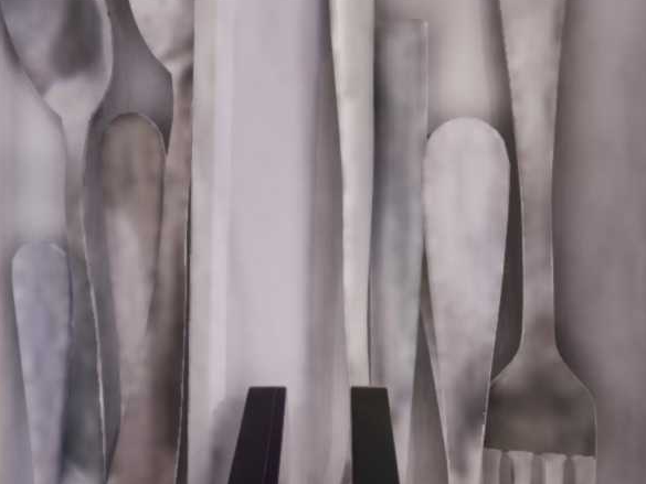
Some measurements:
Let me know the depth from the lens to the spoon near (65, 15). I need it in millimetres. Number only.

151

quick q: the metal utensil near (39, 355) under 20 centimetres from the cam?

Yes

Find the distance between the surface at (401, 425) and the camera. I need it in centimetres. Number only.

13.0

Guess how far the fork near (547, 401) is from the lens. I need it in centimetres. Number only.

12.6

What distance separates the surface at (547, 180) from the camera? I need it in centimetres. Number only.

11.9

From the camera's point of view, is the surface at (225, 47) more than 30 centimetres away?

No

